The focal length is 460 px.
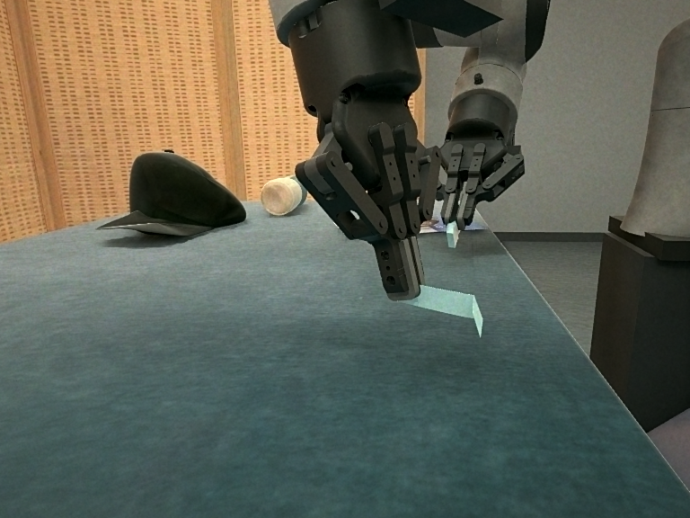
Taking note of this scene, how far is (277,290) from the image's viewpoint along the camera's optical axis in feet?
1.350

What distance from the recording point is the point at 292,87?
4.495ft

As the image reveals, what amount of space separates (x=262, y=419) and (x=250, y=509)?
0.056m

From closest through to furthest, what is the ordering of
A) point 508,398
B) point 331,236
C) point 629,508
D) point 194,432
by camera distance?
point 629,508 → point 194,432 → point 508,398 → point 331,236

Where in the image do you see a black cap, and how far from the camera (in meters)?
[190,192], 0.678 meters

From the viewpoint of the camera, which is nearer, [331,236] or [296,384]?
[296,384]

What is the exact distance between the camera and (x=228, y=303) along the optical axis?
38.2cm

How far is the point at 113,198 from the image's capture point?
1.323 m

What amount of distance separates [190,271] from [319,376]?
276mm

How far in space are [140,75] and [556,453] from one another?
1.410m

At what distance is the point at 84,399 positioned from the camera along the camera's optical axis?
24.0 centimetres

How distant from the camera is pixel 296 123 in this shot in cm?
139.4

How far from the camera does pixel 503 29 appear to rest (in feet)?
1.770

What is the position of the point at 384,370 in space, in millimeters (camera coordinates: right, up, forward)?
(23, -64, 262)

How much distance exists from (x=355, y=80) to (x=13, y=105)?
4.086 feet

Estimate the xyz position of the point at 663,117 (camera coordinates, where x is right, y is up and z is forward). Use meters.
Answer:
(0.354, 0.157, 0.510)

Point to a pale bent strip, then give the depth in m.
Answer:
(451, 301), 0.278 m

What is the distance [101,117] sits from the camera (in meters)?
1.269

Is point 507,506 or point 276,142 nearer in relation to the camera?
point 507,506
